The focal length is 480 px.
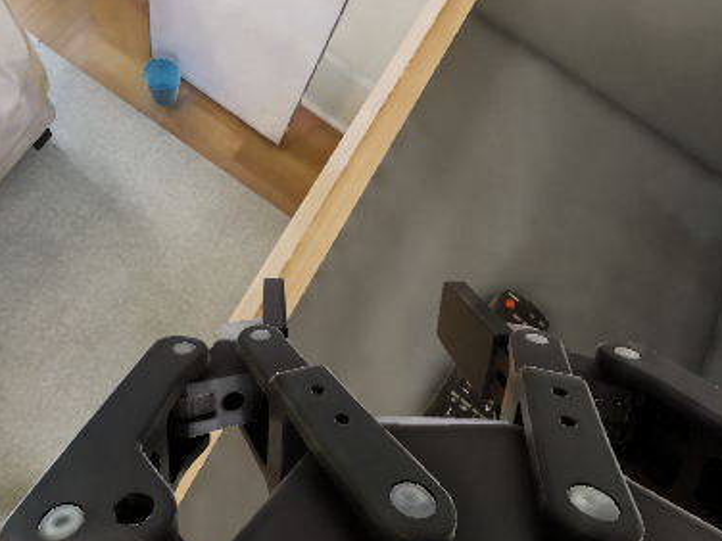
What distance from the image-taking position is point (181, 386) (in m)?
0.097

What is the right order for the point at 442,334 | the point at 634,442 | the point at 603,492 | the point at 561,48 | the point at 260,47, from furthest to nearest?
1. the point at 260,47
2. the point at 561,48
3. the point at 442,334
4. the point at 634,442
5. the point at 603,492

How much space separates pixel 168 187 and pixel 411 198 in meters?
0.645

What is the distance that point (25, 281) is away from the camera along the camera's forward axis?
78.6 centimetres

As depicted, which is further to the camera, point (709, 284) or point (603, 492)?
point (709, 284)

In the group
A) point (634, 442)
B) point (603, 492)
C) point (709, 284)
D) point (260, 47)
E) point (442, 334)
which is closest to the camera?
point (603, 492)

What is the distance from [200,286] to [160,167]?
0.263 meters

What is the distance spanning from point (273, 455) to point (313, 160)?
0.991m

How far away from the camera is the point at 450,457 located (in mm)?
89

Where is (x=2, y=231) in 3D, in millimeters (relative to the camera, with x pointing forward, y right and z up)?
(782, -683, 75)

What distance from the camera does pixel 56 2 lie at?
0.888 meters

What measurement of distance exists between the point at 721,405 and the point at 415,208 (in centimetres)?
35.3

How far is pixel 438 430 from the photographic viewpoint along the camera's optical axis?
9.6 centimetres

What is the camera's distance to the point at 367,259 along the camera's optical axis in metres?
0.431

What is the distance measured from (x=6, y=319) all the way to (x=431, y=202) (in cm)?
78.7

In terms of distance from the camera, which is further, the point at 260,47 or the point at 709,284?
the point at 260,47

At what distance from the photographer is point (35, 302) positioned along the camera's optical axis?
78.7 centimetres

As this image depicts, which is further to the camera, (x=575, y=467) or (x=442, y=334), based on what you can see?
(x=442, y=334)

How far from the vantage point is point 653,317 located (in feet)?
1.727

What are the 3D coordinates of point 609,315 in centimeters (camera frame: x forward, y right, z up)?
(50.9, 22.4, -3.9)

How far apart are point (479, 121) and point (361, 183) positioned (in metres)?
0.272

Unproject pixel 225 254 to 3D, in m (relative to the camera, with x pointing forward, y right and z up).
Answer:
(0.931, -0.286, 0.037)

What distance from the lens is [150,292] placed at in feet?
2.841
